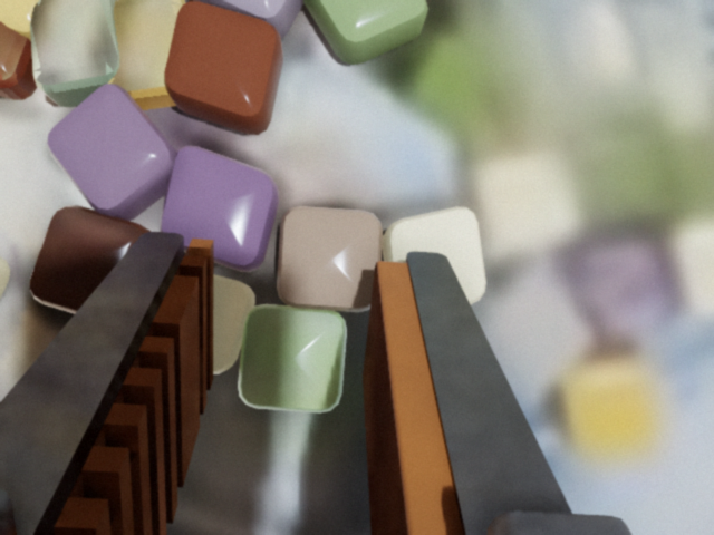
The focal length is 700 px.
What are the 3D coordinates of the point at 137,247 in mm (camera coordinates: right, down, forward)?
(-20, -2, 65)

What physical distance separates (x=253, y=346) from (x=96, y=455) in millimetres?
35

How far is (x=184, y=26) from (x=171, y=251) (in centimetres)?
2.8

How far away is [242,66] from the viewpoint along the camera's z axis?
76mm

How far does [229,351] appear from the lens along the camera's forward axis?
0.074 meters

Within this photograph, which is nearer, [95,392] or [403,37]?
[95,392]

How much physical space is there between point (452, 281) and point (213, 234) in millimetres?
27

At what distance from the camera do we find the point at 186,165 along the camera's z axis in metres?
0.075

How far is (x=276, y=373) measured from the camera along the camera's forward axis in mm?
73

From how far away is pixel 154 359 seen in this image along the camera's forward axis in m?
0.049

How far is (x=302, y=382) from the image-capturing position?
0.074 meters

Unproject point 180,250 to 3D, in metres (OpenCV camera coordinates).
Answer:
(-0.017, -0.002, 0.066)

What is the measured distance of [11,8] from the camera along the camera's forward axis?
0.075 metres

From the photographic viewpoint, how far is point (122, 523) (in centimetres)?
4.0

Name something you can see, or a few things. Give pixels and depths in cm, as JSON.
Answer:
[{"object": "loose green tile", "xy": [290, 367], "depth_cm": 7.3}]

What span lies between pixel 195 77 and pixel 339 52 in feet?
0.056

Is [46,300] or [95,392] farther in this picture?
[46,300]
